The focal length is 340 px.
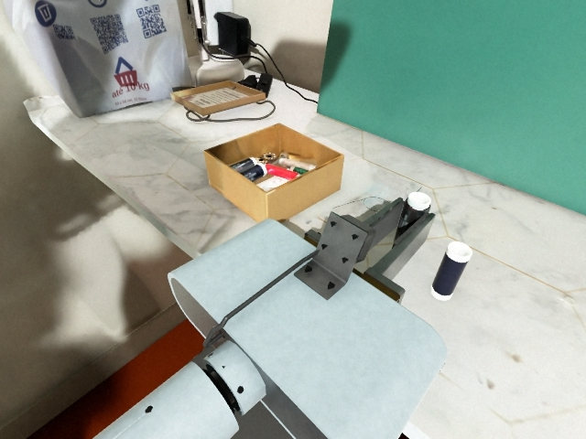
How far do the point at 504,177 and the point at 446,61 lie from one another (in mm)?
174

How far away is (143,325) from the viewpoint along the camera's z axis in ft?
3.602

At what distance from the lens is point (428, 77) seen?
47.4 centimetres

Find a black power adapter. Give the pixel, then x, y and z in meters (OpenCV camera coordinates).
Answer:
(239, 40), at (-0.118, -0.395, 0.740)

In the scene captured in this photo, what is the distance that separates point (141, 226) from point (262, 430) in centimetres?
61.3

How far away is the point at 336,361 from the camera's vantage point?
0.166 meters

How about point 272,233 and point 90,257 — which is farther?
point 90,257

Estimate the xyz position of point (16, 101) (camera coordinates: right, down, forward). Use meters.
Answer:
(-0.496, -0.211, 0.603)

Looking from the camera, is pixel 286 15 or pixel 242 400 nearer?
pixel 242 400

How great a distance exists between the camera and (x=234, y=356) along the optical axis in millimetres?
174

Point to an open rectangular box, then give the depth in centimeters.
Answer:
(236, 191), 39.3 centimeters

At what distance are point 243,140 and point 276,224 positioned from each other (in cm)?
23.1

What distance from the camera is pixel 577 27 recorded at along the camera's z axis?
35.4 centimetres

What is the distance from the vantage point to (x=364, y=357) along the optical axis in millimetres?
169

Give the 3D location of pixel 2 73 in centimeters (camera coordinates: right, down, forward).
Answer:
(-49.5, -24.9, 57.2)

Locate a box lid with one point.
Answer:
[201, 103]

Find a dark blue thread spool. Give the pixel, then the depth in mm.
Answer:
[457, 258], 274 mm

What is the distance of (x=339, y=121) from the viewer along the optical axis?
604 millimetres

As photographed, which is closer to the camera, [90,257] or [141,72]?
[141,72]

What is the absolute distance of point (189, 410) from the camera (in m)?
0.151

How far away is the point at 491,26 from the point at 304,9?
1.193 ft
